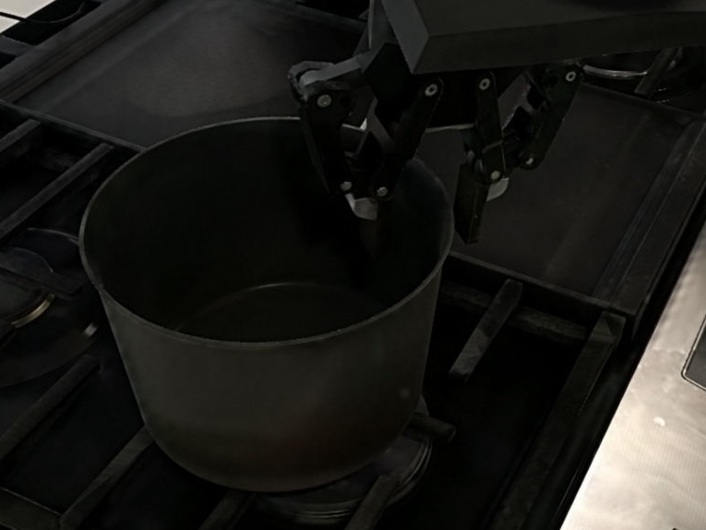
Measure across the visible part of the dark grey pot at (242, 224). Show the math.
Actual span: about 18.9 cm
Opposite edges: (215, 482), (289, 117)
Span in the image = sqrt((289 - 215)^2 + (482 - 117)^2) = 372 px
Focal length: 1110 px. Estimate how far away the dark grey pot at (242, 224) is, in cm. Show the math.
Depth = focal length * actual span / span in the image = 1110 * 18.9 / 372 = 56.4 cm
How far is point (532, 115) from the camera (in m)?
0.55
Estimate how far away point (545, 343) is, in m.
0.68
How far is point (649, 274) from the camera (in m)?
0.67
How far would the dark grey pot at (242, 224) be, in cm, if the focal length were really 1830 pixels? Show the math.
Depth = focal length * actual span / span in the image = 1830 * 18.9 / 372 = 93.0 cm
